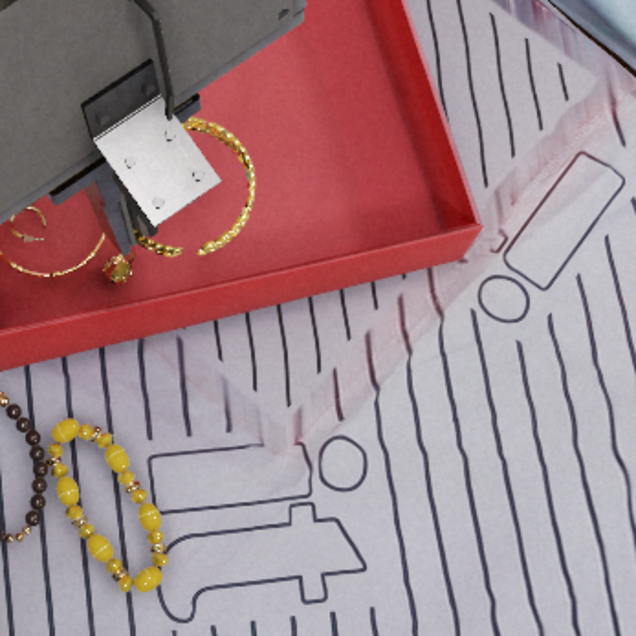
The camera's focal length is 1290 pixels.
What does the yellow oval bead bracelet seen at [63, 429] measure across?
3.5 centimeters
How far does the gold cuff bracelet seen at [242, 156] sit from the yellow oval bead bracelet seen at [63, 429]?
17.3 centimeters
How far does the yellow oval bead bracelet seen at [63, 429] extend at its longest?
9.2 centimeters
